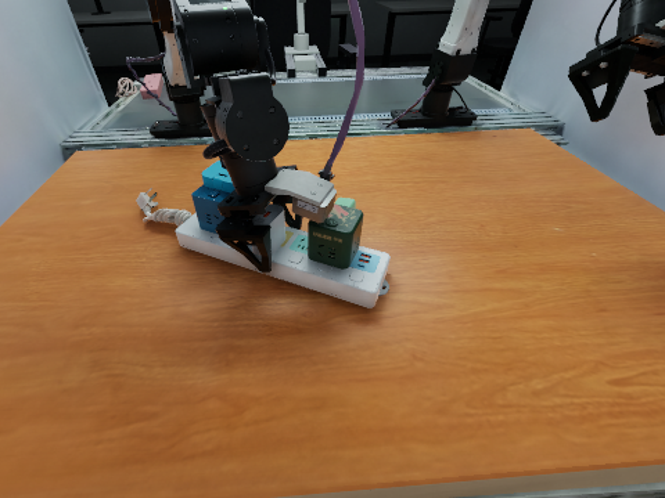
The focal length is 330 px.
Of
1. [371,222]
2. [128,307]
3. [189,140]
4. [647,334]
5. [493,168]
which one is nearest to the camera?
[128,307]

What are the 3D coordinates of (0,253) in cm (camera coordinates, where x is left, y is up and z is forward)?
(50.4, -0.8, 43.6)

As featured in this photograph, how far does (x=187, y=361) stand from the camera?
1.101ft

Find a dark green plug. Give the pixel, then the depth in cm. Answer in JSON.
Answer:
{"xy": [322, 248], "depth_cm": 40.2}

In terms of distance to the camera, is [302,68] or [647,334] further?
[302,68]

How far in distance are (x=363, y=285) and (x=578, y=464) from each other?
23.6cm

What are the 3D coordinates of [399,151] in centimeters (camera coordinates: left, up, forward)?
(-14.1, 21.6, 74.7)

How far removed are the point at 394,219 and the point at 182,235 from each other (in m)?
0.334

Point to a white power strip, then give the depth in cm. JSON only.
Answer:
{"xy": [359, 287], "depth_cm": 39.5}

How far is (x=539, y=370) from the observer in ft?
1.196

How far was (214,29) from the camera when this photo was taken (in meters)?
0.289

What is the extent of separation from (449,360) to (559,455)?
0.108 metres

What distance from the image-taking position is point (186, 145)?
73.7cm

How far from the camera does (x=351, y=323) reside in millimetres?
390

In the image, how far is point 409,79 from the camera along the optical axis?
3.962ft

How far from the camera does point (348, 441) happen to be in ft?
0.964

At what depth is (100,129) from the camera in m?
0.808

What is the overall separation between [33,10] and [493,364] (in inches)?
43.71

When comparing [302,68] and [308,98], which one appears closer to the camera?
[308,98]
